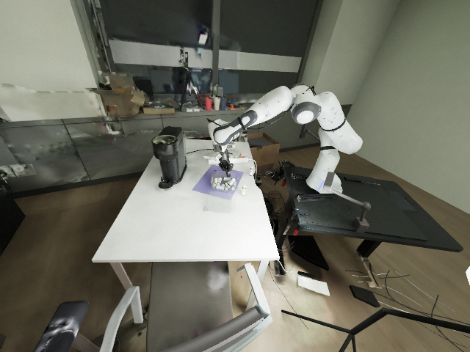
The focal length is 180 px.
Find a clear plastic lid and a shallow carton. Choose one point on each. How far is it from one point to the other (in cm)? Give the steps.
Clear plastic lid: at (227, 200), depth ≈ 107.5 cm
Shallow carton: at (163, 109), depth ≈ 204.0 cm
Offset across the image ≈ 115.9 cm
Depth offset = 204.0 - 107.5 = 96.5 cm
Total distance = √(offset across the image² + depth offset²) = √(115.9² + 96.5²) = 150.8 cm
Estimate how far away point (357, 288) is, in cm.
145.2
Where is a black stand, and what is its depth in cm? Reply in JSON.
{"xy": [422, 319], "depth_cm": 59.2}
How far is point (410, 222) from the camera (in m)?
1.093
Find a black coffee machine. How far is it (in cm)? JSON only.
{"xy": [162, 148], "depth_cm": 99.6}
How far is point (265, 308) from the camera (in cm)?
73.0
